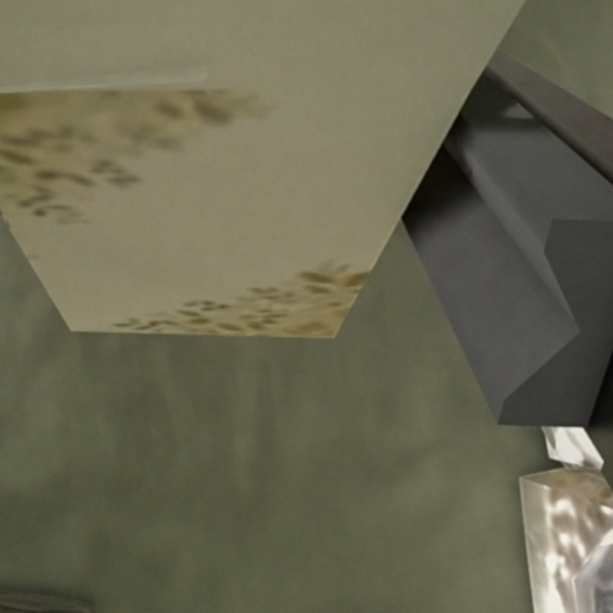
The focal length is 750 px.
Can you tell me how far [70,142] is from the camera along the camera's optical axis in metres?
0.075

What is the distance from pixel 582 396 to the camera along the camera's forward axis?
66mm

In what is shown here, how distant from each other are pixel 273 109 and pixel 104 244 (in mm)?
41

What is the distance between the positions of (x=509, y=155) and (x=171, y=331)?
9.3cm

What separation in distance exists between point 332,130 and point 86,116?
25 millimetres

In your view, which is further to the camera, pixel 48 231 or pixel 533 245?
pixel 48 231

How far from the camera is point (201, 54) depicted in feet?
0.205

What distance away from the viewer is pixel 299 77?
0.067m

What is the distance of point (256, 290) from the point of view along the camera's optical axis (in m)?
0.124

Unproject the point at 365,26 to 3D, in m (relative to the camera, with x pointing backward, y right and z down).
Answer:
(-0.061, 0.005, -0.023)

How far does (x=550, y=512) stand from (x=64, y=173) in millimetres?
254

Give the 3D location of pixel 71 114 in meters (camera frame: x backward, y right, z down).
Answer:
(-0.070, -0.023, -0.019)

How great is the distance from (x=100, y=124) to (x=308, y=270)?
0.050 meters

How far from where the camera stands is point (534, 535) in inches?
11.84

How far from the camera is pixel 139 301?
12.8cm

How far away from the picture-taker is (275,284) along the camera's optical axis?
0.122 meters

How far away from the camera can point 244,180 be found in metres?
0.086

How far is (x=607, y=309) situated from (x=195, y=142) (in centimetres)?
4.2

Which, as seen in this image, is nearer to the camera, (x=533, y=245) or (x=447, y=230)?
(x=533, y=245)

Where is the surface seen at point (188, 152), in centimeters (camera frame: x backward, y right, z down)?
(-7.9, -1.3, -1.7)
